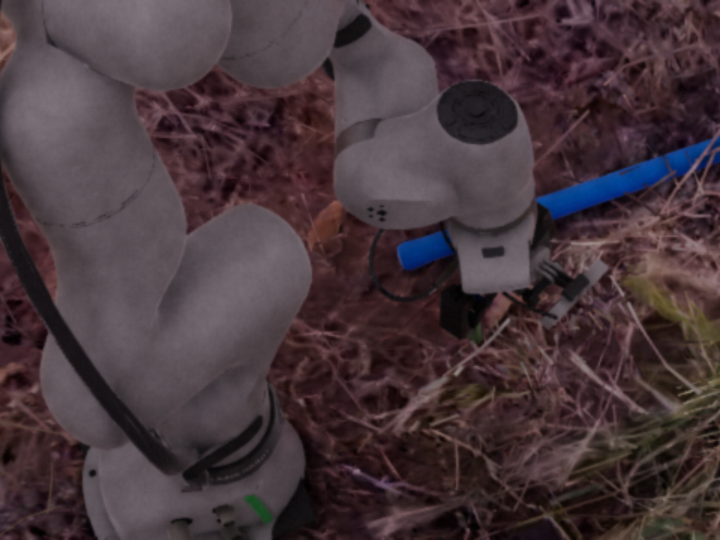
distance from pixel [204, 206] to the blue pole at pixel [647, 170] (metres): 0.48
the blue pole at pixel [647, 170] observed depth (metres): 1.98
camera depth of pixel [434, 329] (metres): 1.95
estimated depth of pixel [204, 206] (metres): 2.04
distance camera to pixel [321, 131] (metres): 2.08
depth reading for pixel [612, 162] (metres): 2.03
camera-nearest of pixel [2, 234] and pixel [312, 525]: pixel [2, 234]
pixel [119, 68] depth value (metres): 1.34
